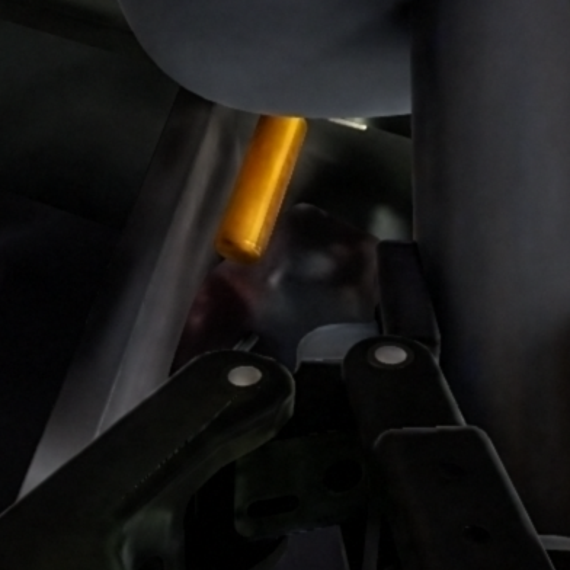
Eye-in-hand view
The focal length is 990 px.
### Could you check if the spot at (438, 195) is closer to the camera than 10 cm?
no

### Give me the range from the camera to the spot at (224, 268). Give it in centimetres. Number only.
74.3

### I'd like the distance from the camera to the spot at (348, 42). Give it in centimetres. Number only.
19.6

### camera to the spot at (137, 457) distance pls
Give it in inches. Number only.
4.1

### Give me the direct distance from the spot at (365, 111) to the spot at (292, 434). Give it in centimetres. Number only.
12.9

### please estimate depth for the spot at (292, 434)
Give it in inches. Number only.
4.7

